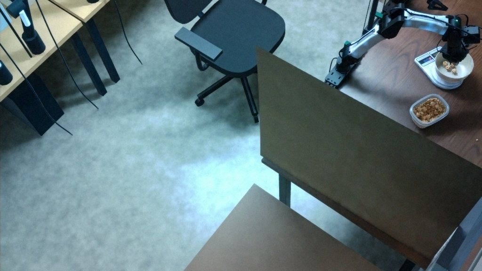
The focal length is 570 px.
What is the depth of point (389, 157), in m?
1.87
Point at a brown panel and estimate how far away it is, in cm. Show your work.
Position in the image: (337, 160)
Edge pixels: (259, 106), (464, 218)
Apparent size = sqrt((464 - 259)**2 + (218 - 106)**2) = 234 px
Real size ~ 81.7 cm
Distance = focal length * real size / apparent size = 570 * 81.7 / 234 = 199.0 cm
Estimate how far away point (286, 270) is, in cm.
227.3
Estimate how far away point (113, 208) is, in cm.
324.8
